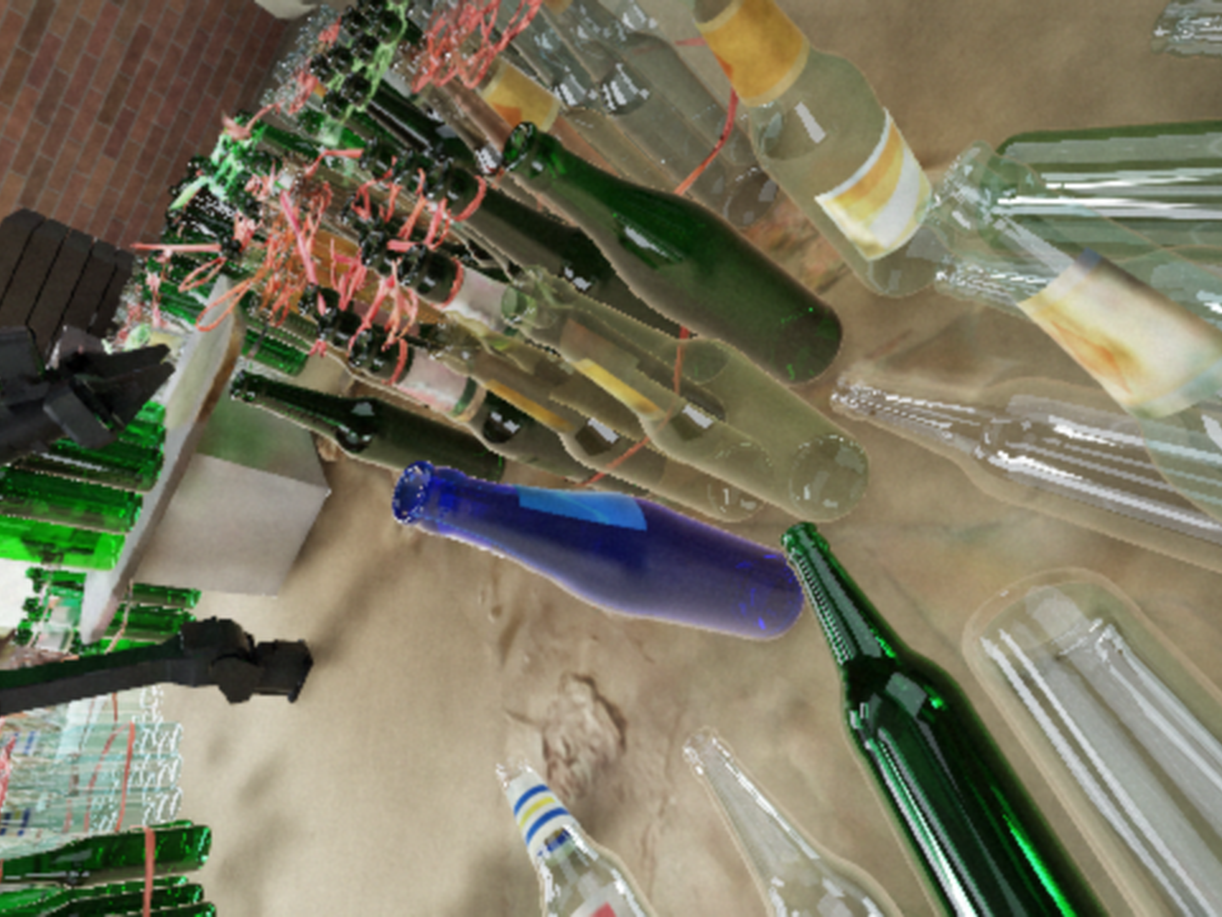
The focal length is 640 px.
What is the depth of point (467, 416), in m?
0.425
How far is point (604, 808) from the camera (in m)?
0.479
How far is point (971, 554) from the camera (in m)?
0.362
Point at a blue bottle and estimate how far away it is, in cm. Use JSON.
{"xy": [691, 571], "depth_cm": 33.1}
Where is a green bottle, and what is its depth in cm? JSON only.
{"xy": [927, 788], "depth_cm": 28.4}
